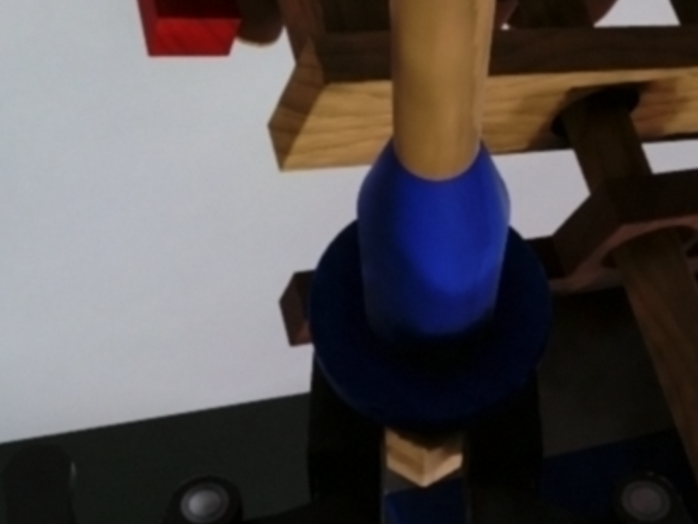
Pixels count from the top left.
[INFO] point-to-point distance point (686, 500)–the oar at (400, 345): 0.122 m.
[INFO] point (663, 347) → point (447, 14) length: 0.140 m.
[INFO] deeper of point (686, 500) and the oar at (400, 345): Point (686, 500).
